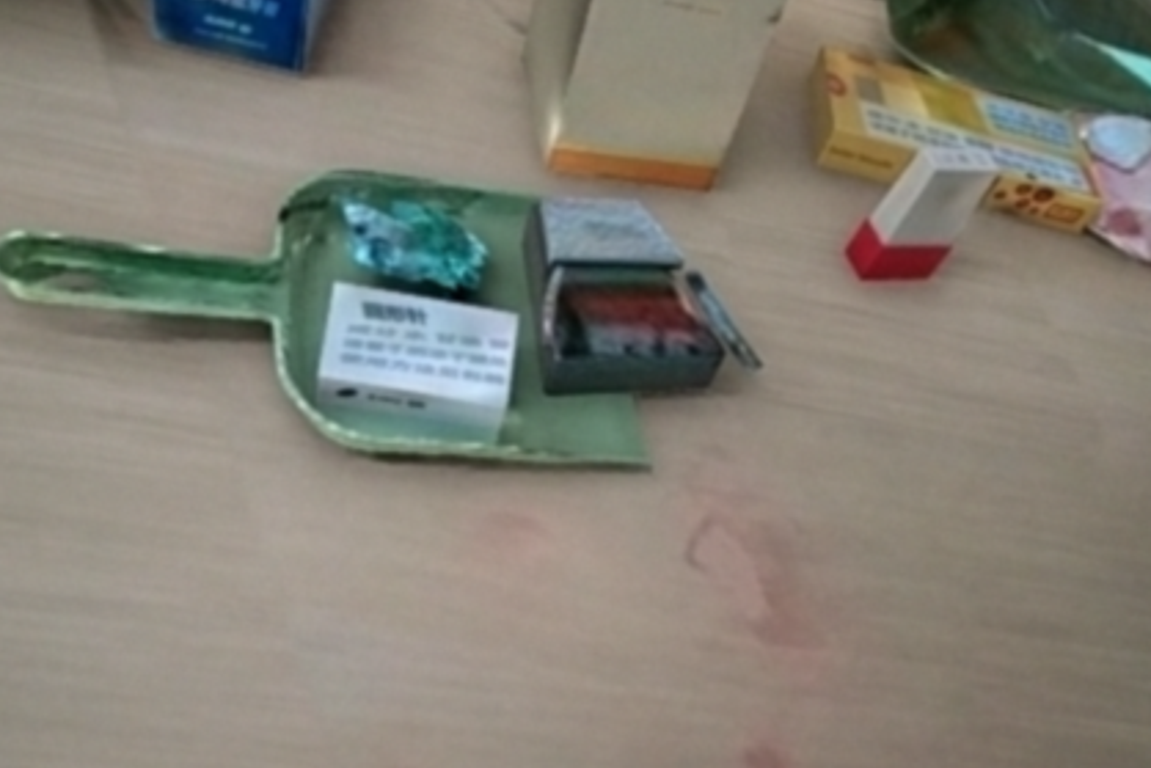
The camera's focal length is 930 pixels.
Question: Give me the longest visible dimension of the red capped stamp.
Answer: ~70 millimeters

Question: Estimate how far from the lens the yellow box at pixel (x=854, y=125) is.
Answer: ~446 millimeters

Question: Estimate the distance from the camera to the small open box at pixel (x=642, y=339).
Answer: ~315 millimeters

